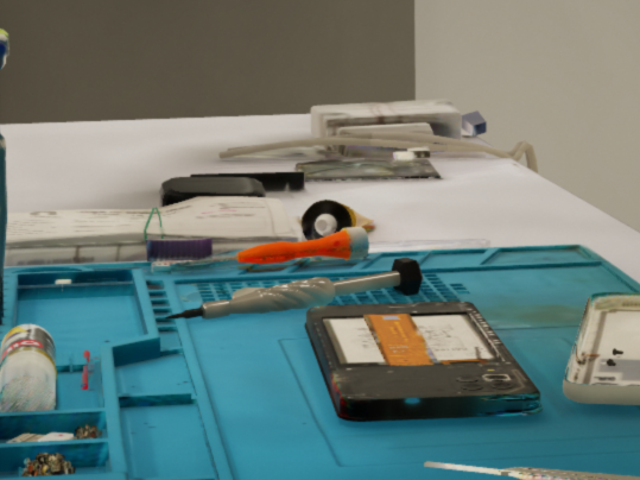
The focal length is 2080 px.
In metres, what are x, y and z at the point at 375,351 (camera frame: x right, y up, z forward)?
(0.022, -0.044, 0.830)

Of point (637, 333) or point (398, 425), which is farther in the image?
point (637, 333)

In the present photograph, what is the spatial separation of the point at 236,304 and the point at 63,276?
10.8cm

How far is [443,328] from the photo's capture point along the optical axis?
868 millimetres

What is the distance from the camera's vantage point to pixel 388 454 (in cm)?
71.9

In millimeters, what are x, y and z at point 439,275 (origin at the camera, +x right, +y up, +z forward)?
(59, -17, 1023)

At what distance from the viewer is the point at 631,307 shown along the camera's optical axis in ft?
3.04

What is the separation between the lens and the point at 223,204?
112.5 cm

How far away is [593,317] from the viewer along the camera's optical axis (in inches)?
35.80

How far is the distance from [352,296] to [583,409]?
0.731ft

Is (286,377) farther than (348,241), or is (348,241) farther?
(348,241)

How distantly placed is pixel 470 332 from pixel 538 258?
0.21m

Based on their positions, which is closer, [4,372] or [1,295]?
[4,372]

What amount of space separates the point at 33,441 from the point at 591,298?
0.29 m

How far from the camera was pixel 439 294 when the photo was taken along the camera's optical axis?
97.9cm

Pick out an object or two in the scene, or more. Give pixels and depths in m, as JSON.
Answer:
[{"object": "silver screwdriver", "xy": [322, 295], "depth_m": 0.952}, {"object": "bottle", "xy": [30, 365], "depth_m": 0.765}, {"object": "beige cable", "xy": [517, 156], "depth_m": 1.438}, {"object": "metal tweezers", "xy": [539, 473], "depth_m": 0.644}]

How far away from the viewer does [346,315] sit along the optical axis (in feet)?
2.93

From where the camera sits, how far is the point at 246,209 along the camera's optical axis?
1.11 m
